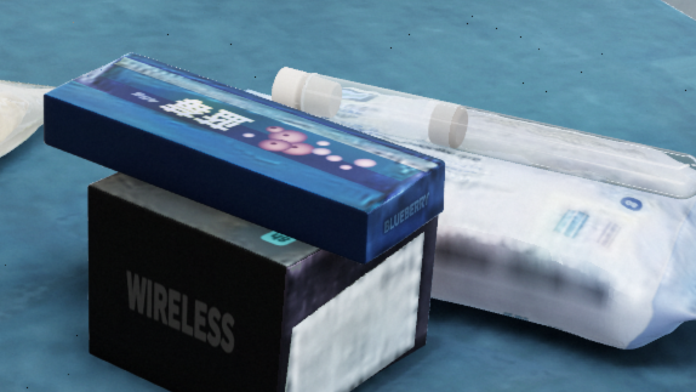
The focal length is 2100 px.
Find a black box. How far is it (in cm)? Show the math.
Pixel: (291, 313)
Edges: (88, 292), (426, 337)
Span in the image = sqrt((426 - 88)**2 + (337 - 292)**2) = 341 px
Physical span ~ 14.1 cm
Depth = focal length * physical span / span in the image = 2100 * 14.1 / 341 = 86.8 cm
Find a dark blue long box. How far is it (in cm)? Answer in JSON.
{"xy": [364, 199], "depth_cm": 79.0}
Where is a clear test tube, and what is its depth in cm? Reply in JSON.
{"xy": [672, 165], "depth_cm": 89.8}
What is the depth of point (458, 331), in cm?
90.7
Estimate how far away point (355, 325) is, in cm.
83.9
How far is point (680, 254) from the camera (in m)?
0.895
